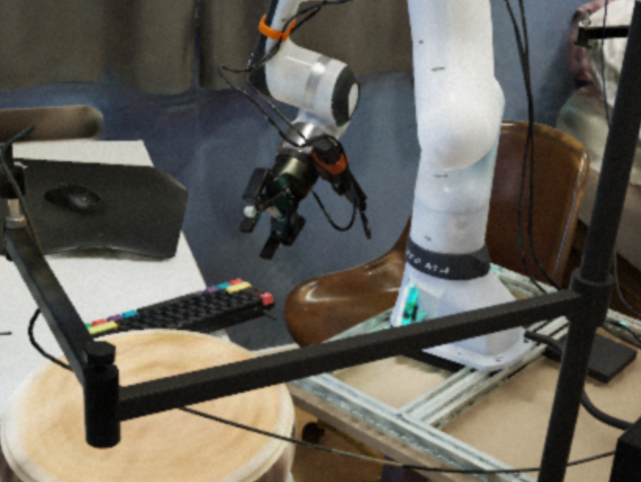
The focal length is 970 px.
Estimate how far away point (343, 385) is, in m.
1.31
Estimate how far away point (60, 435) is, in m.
1.10
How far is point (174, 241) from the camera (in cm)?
173.6
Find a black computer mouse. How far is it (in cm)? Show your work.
Pixel: (85, 199)
Edges: (44, 195), (104, 201)
Apparent size = sqrt((104 - 44)^2 + (201 - 195)^2) = 60 px
Actual size ≈ 11.5 cm
Distance from the camera = focal length * actual size / apparent size = 970 * 11.5 / 60 = 185.9 cm
